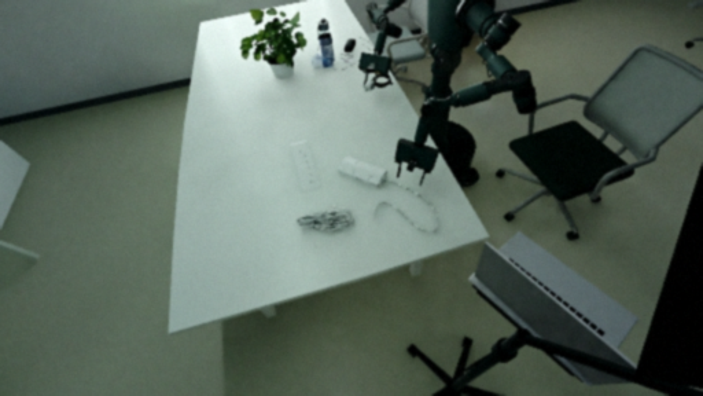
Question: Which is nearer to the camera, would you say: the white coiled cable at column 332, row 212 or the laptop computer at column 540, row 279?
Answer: The laptop computer.

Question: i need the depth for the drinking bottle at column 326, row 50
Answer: 1.93 m.

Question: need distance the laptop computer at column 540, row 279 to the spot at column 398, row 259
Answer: 0.46 m.

